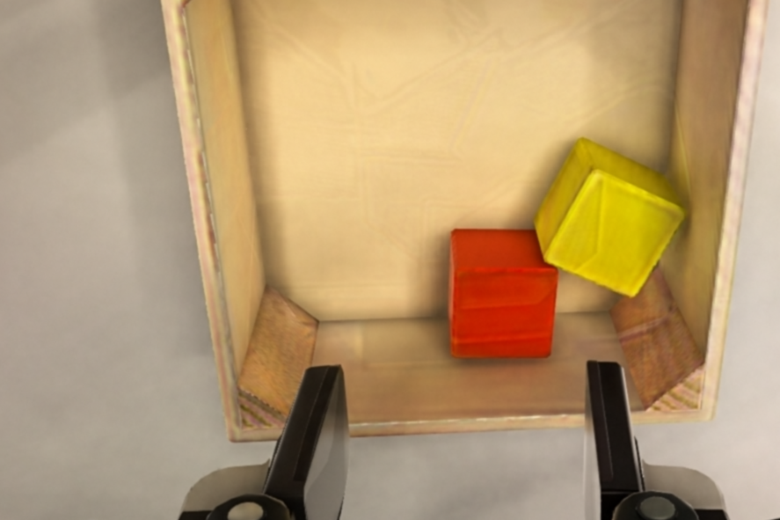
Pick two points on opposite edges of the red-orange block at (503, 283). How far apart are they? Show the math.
True size ≈ 3.9 cm
Edge pixels: (503, 228), (503, 357)
Size in the image = 357 − 228 = 129 px
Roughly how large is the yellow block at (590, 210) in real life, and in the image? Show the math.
True size ≈ 3.9 cm
Edge pixels: (550, 188), (663, 251)
Size in the image = √((663 − 550)² + (251 − 188)²) = 129 px
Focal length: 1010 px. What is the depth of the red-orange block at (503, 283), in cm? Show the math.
Distance = focal length × true size ÷ size in the image = 1010 × 3.9 ÷ 129 = 30.5 cm
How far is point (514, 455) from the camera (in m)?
0.351
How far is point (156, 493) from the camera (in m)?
0.346
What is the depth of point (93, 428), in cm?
33.1
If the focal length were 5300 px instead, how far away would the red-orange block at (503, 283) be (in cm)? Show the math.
Distance = focal length × true size ÷ size in the image = 5300 × 3.9 ÷ 129 = 160.2 cm
